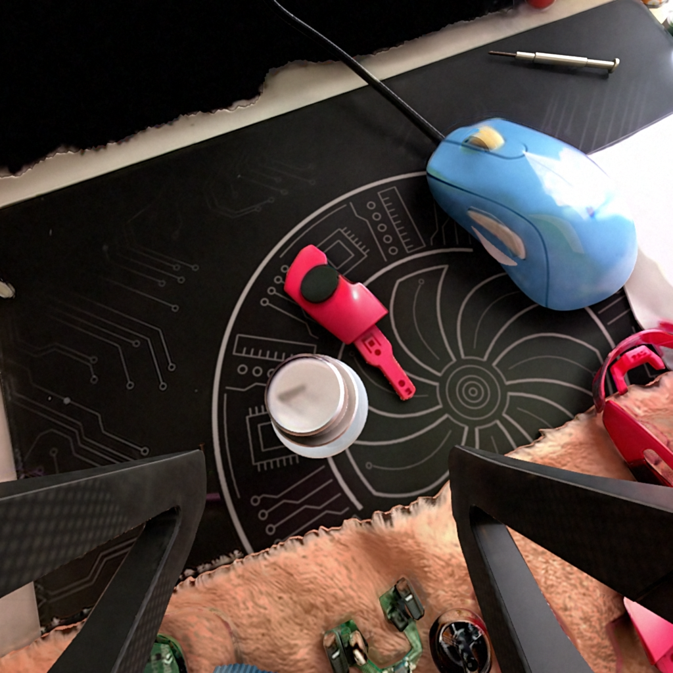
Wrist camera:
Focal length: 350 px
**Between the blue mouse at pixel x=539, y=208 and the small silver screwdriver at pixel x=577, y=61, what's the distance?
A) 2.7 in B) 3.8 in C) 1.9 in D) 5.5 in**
D

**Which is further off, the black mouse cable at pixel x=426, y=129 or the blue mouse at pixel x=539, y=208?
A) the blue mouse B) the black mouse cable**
B

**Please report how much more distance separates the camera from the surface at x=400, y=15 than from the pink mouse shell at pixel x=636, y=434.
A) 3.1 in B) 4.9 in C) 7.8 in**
A

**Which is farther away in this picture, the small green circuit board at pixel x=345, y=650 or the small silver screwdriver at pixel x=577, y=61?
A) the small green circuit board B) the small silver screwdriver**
B

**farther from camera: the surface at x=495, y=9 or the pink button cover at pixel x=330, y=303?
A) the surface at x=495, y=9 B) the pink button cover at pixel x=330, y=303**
A

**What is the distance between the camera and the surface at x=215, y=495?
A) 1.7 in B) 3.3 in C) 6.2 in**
C

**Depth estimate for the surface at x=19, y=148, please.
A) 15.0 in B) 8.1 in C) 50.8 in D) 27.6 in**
B

